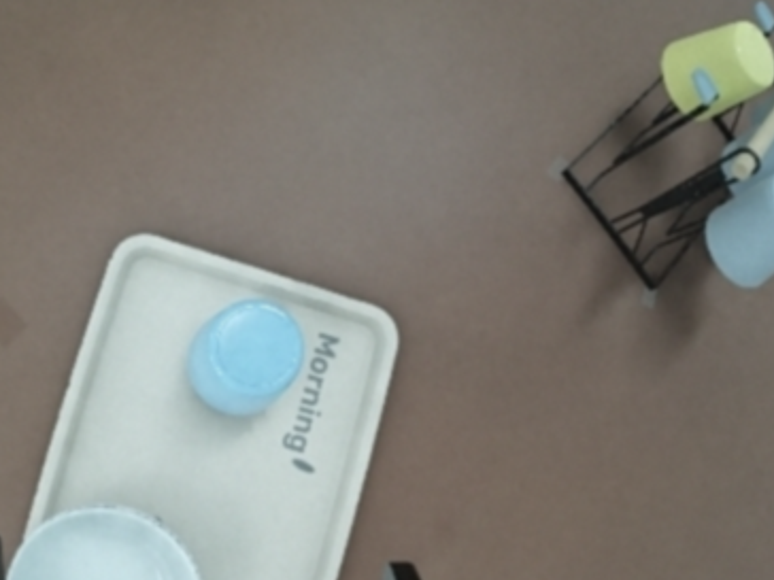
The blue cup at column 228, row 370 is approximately 0.063 metres in width.
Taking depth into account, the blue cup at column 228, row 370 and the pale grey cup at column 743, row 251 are 0.396 metres apart.
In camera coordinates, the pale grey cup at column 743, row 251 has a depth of 0.450 metres.
